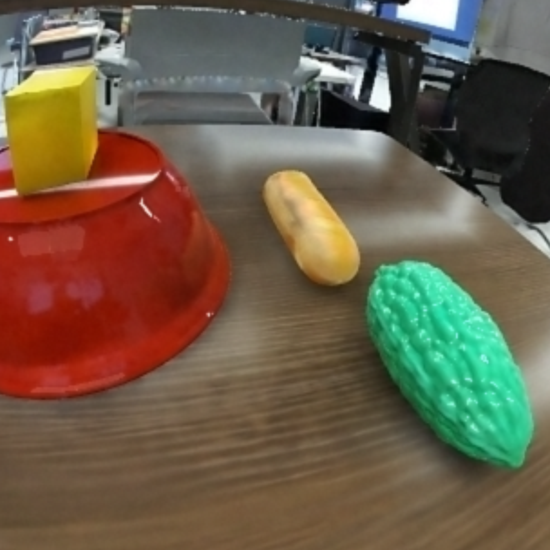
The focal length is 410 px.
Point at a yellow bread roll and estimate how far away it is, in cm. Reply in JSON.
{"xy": [312, 223], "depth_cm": 20.3}
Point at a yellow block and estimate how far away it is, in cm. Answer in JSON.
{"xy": [67, 105], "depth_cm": 11.6}
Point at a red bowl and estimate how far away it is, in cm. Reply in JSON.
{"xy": [71, 313], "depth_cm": 11.6}
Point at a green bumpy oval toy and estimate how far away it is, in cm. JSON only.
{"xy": [417, 342], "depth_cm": 13.0}
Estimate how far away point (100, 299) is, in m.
0.122
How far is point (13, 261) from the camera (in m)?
0.106
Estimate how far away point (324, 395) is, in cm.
14.5
